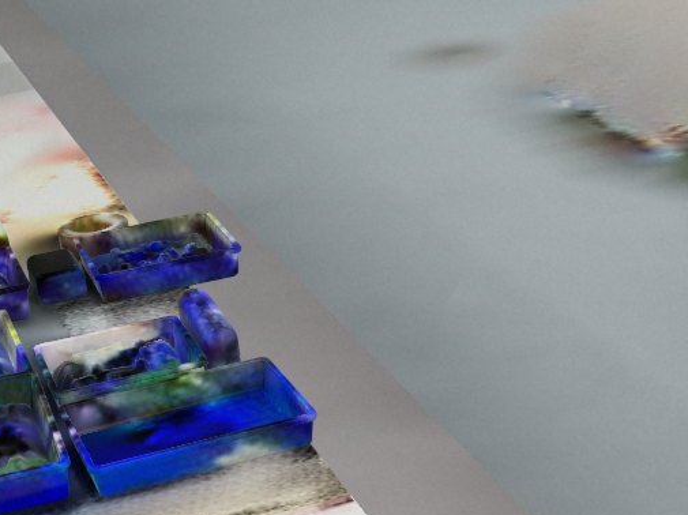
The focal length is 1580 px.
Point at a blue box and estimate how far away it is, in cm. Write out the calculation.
Position in the image: (177, 228)
Edge pixels: (86, 271), (235, 240)
Size in pixels = sqrt((235 - 86)^2 + (271 - 240)^2) = 152 px
Actual size: about 11.5 cm
Distance from the camera = focal length * actual size / size in pixels = 1580 * 11.5 / 152 = 119.5 cm
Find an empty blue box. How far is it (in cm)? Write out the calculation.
Position in the image: (158, 443)
Edge pixels: (77, 452), (302, 396)
Size in pixels = sqrt((302 - 77)^2 + (452 - 396)^2) = 232 px
Actual size: about 13.7 cm
Distance from the camera = focal length * actual size / size in pixels = 1580 * 13.7 / 232 = 93.3 cm
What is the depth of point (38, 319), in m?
1.156
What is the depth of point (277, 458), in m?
0.912
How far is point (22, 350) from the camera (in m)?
1.050
